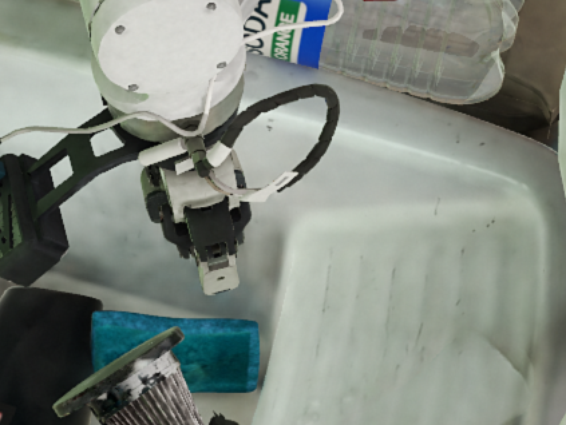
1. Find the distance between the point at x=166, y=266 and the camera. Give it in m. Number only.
1.82
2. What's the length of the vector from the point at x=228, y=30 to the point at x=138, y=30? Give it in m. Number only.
0.05
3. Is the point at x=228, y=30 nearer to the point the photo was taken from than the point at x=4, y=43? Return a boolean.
true
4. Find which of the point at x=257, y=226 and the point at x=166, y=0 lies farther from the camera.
point at x=257, y=226
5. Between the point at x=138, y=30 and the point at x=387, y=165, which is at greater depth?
point at x=387, y=165
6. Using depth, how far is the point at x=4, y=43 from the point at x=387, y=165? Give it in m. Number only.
0.25
